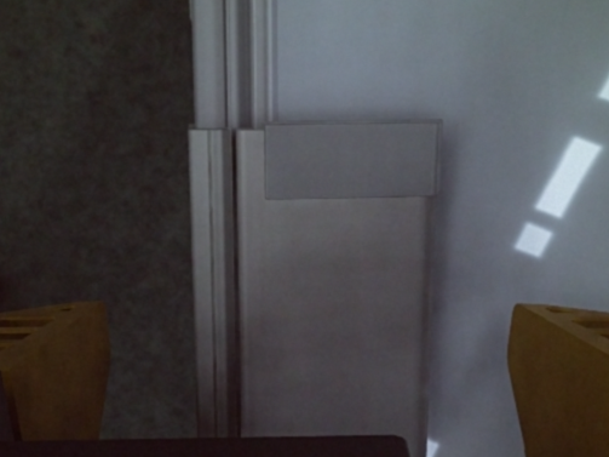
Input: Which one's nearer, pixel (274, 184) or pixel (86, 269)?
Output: Pixel (274, 184).
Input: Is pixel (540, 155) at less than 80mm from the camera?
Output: No.
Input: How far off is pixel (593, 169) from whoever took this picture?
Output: 182mm.
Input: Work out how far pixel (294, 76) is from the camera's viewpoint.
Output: 170mm.
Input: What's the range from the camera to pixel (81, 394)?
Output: 145mm.
